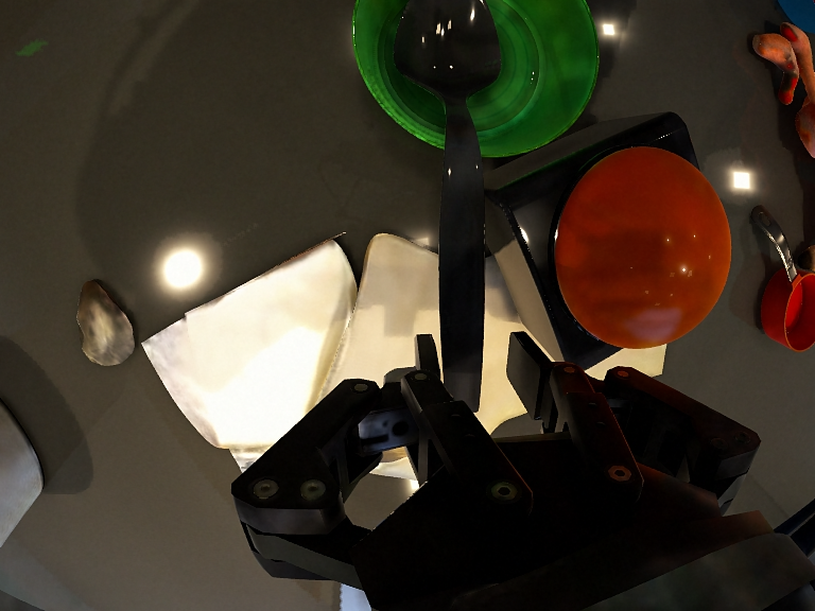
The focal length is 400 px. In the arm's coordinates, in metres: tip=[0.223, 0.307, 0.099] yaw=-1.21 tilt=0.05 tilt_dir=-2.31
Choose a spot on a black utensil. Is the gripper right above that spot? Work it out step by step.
Black utensil: pixel (466, 66)
Where the gripper would land: (467, 346)
Error right in the image ≈ 0.010 m
Error up in the image ≈ 0.134 m
Image right, in the arm's axes = (cos(yaw), sin(yaw)) = (cos(-1.21), sin(-1.21)) = (0.353, -0.936)
Image up, in the arm's axes = (-sin(yaw), cos(yaw)) = (0.936, 0.353)
Move = error right · image right + error up · image up = 0.010 · (0.353, -0.936) + 0.134 · (0.936, 0.353) = (0.129, 0.038) m
New position = tip + move = (0.223, 0.307) + (0.129, 0.038) = (0.352, 0.345) m
Distance to move = √(0.129² + 0.038²) = 0.134 m
Lined up (within 0.02 m)? 0.134 ≥ 0.02, so no
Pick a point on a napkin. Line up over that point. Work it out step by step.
Napkin: pixel (229, 373)
Where the gripper would land: (467, 346)
Error right in the image ≈ -0.142 m
Error up in the image ≈ -0.051 m
Image right, in the arm's axes = (cos(yaw), sin(yaw)) = (cos(-1.21), sin(-1.21)) = (0.353, -0.936)
Image up, in the arm's axes = (-sin(yaw), cos(yaw)) = (0.936, 0.353)
Move = error right · image right + error up · image up = -0.142 · (0.353, -0.936) + (-0.051) · (0.936, 0.353) = (-0.098, 0.115) m
New position = tip + move = (0.223, 0.307) + (-0.098, 0.115) = (0.125, 0.422) m
Distance to move = √((-0.098)² + 0.115²) = 0.151 m
Lined up to begin with (within 0.02 m)? 0.151 ≥ 0.02, so no
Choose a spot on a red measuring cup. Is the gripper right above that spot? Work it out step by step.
Red measuring cup: pixel (798, 334)
Where the gripper would land: (467, 346)
Error right in the image ≈ 0.352 m
Error up in the image ≈ -0.038 m, after correcting for the viewing angle (in raw pixels, the point is above the landing spot)
Image right, in the arm's axes = (cos(yaw), sin(yaw)) = (cos(-1.21), sin(-1.21)) = (0.353, -0.936)
Image up, in the arm's axes = (-sin(yaw), cos(yaw)) = (0.936, 0.353)
Move = error right · image right + error up · image up = 0.352 · (0.353, -0.936) + (-0.038) · (0.936, 0.353) = (0.089, -0.343) m
New position = tip + move = (0.223, 0.307) + (0.089, -0.343) = (0.312, -0.036) m
Distance to move = √(0.089² + (-0.343)²) = 0.354 m
Lined up (within 0.02 m)? 0.354 ≥ 0.02, so no
